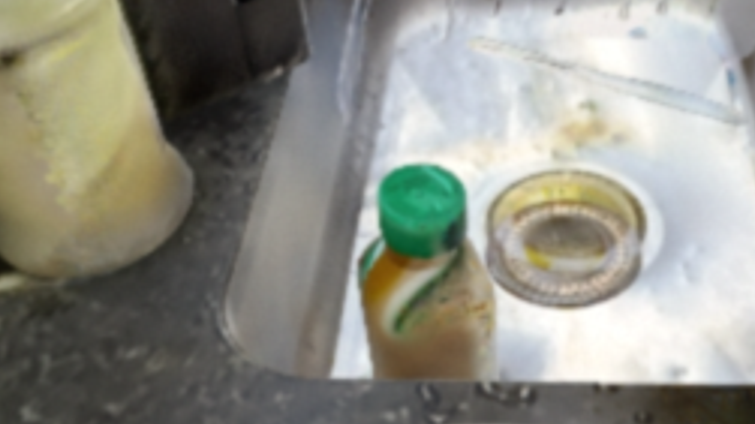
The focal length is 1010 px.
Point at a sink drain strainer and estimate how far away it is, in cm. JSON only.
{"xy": [563, 257], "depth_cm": 58.8}
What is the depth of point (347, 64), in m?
0.659
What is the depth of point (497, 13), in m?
0.755
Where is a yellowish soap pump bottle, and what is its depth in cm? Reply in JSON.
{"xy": [37, 121], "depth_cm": 36.3}
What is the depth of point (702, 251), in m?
0.593
